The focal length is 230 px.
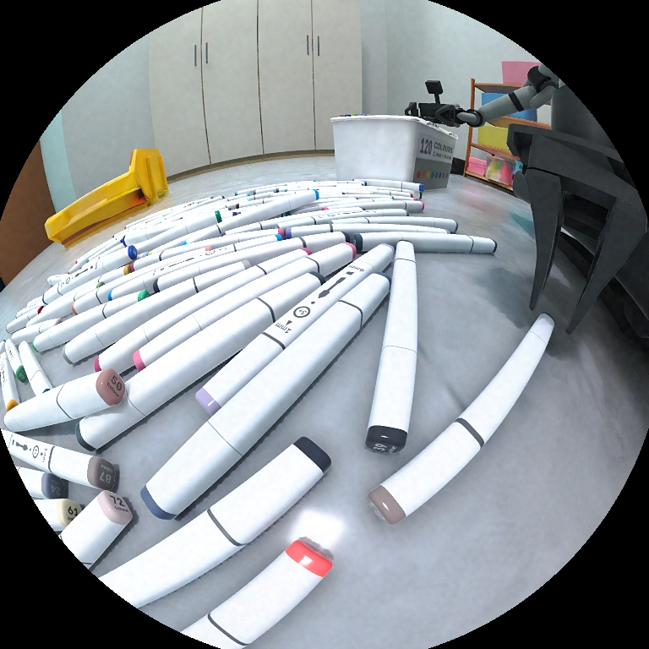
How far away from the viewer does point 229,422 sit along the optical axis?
6.6cm

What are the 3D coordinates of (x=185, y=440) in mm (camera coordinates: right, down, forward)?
(-54, 45, 72)

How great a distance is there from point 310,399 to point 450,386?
0.197 feet

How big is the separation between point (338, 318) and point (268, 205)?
170 mm

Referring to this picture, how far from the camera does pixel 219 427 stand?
0.210ft

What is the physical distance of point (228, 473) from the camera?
0.214 feet

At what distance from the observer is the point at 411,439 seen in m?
0.07

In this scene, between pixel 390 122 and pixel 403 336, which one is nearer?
pixel 403 336

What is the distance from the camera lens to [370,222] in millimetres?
199

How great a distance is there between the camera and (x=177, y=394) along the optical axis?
0.09 meters

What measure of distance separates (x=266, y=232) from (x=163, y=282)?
3.60 inches

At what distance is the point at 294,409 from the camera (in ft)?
0.28

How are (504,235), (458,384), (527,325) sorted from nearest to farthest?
(458,384)
(527,325)
(504,235)

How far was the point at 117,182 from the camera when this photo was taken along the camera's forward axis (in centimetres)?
36.8

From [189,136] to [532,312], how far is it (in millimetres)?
1968

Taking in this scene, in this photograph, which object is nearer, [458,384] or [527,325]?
[458,384]

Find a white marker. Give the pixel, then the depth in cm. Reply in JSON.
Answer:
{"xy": [509, 378], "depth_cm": 7.2}

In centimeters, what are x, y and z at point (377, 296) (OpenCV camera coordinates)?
(2.7, -1.4, 11.6)
